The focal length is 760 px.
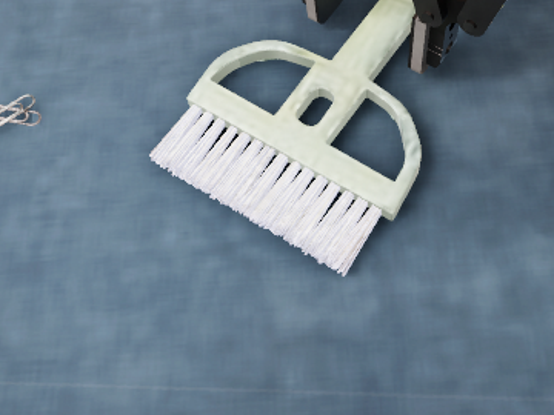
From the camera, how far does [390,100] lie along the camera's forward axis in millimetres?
330

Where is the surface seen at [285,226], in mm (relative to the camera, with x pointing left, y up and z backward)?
(-3, -8, -310)

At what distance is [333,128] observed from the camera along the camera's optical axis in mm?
327

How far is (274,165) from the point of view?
0.324 metres

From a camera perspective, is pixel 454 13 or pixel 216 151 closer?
pixel 454 13

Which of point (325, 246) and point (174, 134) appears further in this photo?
point (174, 134)

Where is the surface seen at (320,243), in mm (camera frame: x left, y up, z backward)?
(-18, -14, -306)

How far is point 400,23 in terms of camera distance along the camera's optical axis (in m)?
0.347

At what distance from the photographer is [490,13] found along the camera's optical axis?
26.9 cm

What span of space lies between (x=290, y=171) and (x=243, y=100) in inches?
1.61

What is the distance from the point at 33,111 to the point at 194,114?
7.6 centimetres

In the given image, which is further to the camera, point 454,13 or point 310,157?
point 310,157

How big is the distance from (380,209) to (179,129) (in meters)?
0.096

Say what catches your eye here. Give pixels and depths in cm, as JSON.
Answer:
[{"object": "green brush", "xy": [285, 205], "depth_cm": 31.6}]

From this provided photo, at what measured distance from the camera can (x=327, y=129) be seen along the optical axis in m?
0.327

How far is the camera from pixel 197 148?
1.091 ft

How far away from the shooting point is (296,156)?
32.3 centimetres

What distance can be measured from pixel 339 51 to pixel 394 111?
0.040m
